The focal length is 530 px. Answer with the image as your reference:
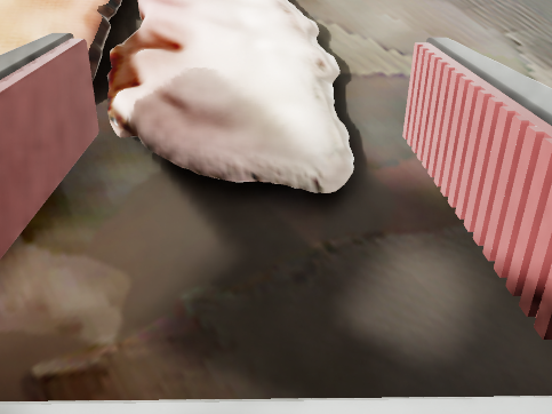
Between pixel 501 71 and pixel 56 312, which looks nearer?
pixel 501 71

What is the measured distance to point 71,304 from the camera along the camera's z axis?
112 mm

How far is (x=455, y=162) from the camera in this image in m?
0.090

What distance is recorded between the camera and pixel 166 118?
0.427 ft

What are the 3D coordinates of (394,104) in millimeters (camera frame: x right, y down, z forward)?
(33, -29, 148)

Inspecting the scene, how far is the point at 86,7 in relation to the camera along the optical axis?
153mm

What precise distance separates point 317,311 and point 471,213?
0.139 ft

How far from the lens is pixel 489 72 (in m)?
0.086

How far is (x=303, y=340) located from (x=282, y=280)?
0.014m

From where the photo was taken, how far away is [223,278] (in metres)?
0.116

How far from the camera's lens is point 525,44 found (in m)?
0.165

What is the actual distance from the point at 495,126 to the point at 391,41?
0.096m

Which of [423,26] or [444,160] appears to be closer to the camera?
[444,160]

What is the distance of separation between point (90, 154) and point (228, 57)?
0.045m

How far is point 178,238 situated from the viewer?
12.1 cm

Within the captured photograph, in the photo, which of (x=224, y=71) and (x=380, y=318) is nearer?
(x=380, y=318)

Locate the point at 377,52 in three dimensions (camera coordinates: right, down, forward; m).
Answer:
(0.031, -0.047, 0.160)
